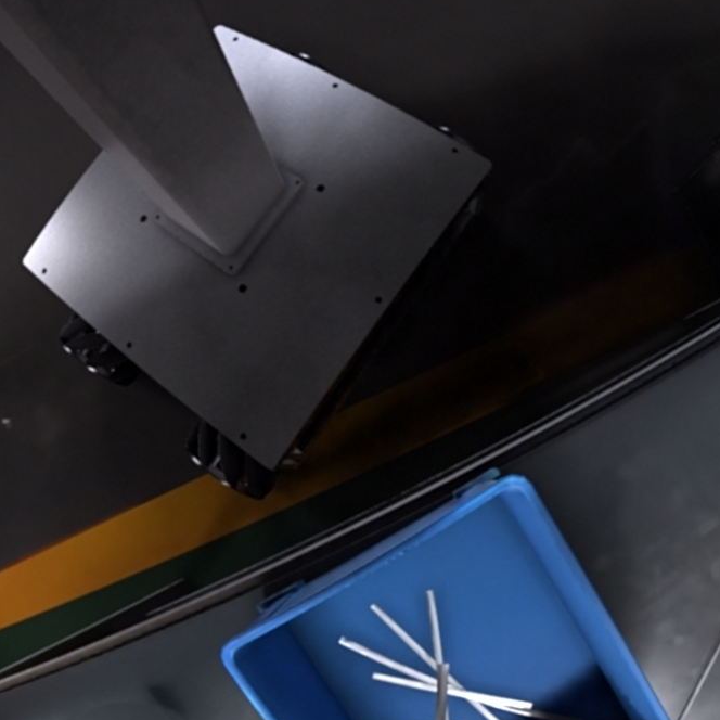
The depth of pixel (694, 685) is 23 cm.
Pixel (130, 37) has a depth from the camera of 38 cm.
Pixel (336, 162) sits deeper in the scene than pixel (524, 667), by 56 cm.
